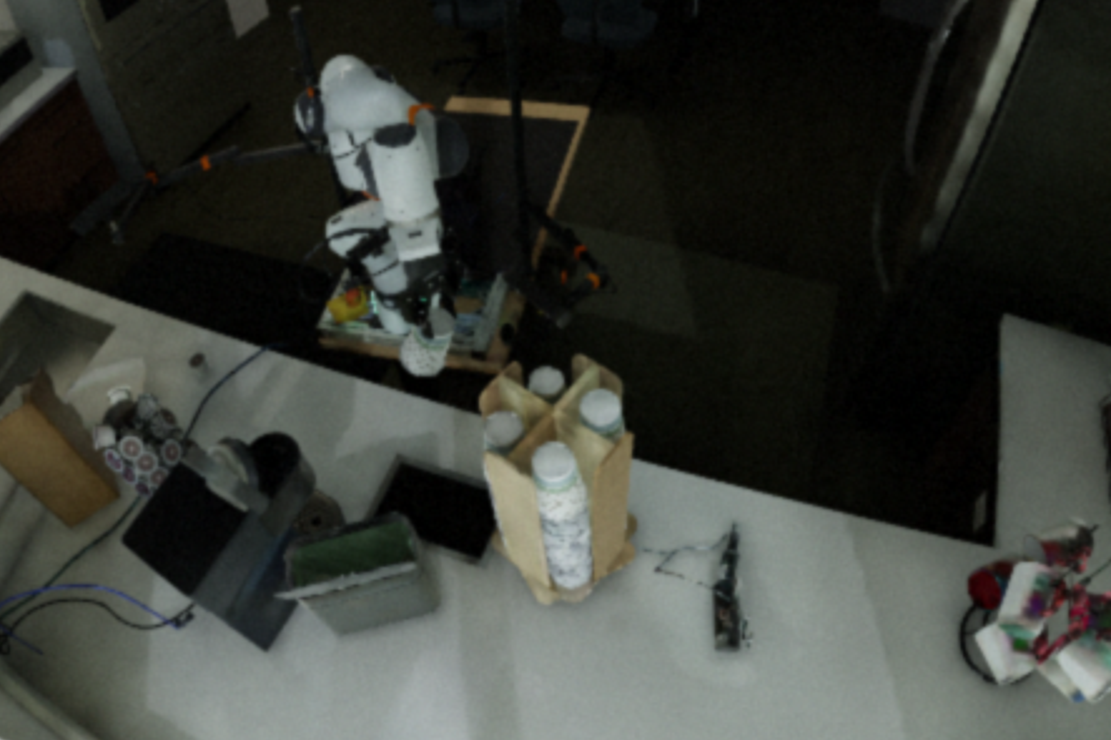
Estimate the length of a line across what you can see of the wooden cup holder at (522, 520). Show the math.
Real span ≈ 21.5 cm
Edge pixels: (491, 485), (629, 473)
Span in pixels = sqrt((629 - 491)^2 + (485 - 473)^2) = 139 px
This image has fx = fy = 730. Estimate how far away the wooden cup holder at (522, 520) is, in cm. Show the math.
Depth = focal length * real span / span in pixels = 730 * 21.5 / 139 = 112.9 cm
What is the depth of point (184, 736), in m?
1.09
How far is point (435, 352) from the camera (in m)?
1.21
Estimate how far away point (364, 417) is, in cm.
157.7
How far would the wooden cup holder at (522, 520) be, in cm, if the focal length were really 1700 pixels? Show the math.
Depth = focal length * real span / span in pixels = 1700 * 21.5 / 139 = 262.9 cm
